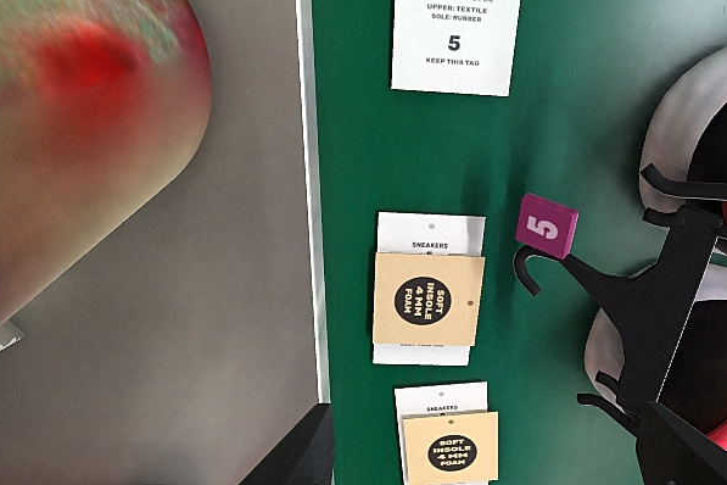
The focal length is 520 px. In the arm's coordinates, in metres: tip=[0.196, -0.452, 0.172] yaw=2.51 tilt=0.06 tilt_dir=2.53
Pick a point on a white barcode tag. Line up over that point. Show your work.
White barcode tag: pixel (440, 10)
Where the gripper would land: (447, 202)
Error right in the image ≈ -0.003 m
Error up in the image ≈ 0.079 m
Image right, in the arm's axes = (cos(yaw), sin(yaw)) = (cos(2.51), sin(2.51)) = (-0.807, 0.590)
Image up, in the arm's axes = (-sin(yaw), cos(yaw)) = (-0.590, -0.807)
Move = error right × image right + error up × image up = -0.003 × (-0.807, 0.590) + 0.079 × (-0.590, -0.807) = (-0.044, -0.066) m
New position = tip + move = (0.196, -0.452) + (-0.044, -0.066) = (0.152, -0.518) m
Length of the move = √((-0.044)² + (-0.066)²) = 0.079 m
Lined up already (within 0.02 m)? 0.079 ≥ 0.02, so no
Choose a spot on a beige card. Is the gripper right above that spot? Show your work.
Beige card: pixel (404, 306)
Where the gripper would land: (447, 202)
Error right in the image ≈ -0.020 m
Error up in the image ≈ -0.048 m
Image right, in the arm's axes = (cos(yaw), sin(yaw)) = (cos(2.51), sin(2.51)) = (-0.807, 0.590)
Image up, in the arm's axes = (-sin(yaw), cos(yaw)) = (-0.590, -0.807)
Move = error right × image right + error up × image up = -0.020 × (-0.807, 0.590) + (-0.048) × (-0.590, -0.807) = (0.044, 0.027) m
New position = tip + move = (0.196, -0.452) + (0.044, 0.027) = (0.240, -0.425) m
Length of the move = √(0.044² + 0.027²) = 0.052 m
Lined up (within 0.02 m)? 0.052 ≥ 0.02, so no
